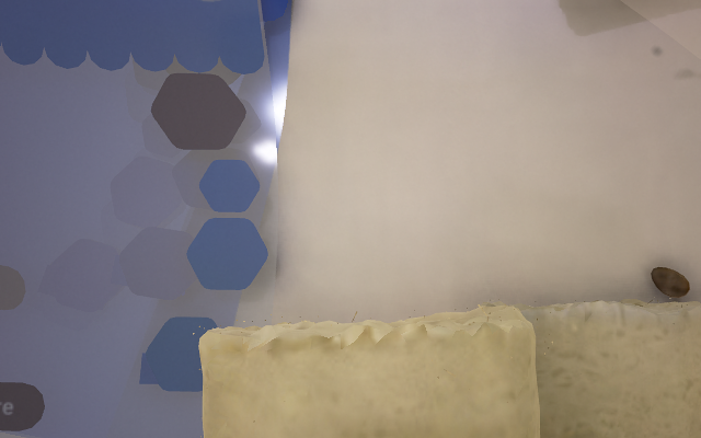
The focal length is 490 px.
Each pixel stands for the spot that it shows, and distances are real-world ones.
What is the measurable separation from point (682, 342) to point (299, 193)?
4.82 inches

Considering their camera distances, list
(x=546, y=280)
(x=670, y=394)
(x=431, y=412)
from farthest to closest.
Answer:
(x=546, y=280)
(x=670, y=394)
(x=431, y=412)

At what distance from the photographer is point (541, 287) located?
0.171 metres

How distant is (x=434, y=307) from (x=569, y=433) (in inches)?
2.25

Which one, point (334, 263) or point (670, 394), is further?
point (334, 263)

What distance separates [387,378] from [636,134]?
15.2 centimetres

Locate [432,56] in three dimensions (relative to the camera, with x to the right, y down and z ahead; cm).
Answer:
(3.0, -6.0, 18.1)

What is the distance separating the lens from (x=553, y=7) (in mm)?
182

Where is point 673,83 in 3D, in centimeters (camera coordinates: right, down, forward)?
(11.6, -4.9, 17.8)

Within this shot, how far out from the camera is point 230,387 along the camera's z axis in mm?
78

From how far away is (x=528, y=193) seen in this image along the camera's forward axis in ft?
0.573

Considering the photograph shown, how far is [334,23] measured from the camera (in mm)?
184

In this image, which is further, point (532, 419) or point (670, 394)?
point (670, 394)

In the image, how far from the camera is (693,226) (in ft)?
0.564

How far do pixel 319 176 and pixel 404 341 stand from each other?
4.36 inches

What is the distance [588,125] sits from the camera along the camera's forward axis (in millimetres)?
177

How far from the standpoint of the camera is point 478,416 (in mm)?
74

